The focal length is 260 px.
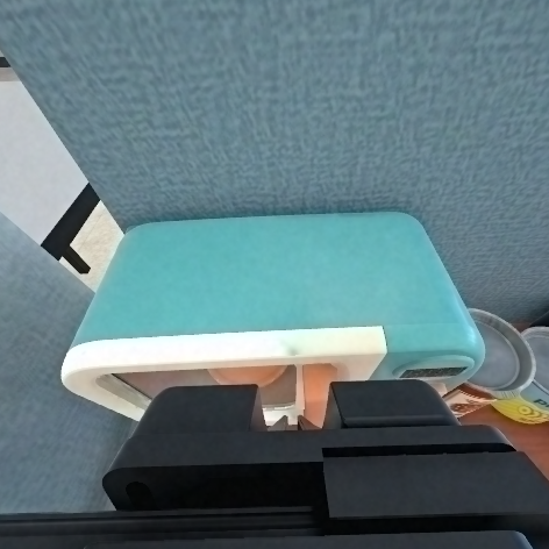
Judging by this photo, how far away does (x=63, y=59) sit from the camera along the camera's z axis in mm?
133

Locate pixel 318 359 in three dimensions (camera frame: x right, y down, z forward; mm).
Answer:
(20, 39, 111)

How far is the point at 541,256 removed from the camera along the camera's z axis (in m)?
0.21

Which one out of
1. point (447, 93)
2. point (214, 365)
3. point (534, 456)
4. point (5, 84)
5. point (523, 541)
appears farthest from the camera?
point (5, 84)

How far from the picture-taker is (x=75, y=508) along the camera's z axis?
7.52 inches

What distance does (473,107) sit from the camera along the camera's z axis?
0.14 metres

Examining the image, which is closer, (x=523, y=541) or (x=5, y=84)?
(x=523, y=541)

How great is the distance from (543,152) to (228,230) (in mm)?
188

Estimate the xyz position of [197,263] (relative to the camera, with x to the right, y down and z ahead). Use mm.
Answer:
(-41, -4, 146)

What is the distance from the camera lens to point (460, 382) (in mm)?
139

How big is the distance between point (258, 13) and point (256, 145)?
4.9cm

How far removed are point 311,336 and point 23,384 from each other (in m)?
0.20

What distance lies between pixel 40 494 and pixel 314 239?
0.838ft

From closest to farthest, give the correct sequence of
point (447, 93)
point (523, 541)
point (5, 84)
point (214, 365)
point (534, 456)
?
point (523, 541)
point (214, 365)
point (447, 93)
point (534, 456)
point (5, 84)

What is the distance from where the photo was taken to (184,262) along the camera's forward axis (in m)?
0.15

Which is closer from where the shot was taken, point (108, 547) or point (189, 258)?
point (108, 547)

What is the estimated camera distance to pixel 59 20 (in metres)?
0.12

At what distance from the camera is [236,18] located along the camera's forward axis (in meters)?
0.12

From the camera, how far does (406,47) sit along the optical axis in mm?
125

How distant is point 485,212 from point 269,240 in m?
0.15

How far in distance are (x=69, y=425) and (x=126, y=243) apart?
0.16 meters

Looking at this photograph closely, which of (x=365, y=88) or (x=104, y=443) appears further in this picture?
(x=104, y=443)

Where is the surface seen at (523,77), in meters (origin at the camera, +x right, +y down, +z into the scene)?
(0.118, -0.090, 0.130)
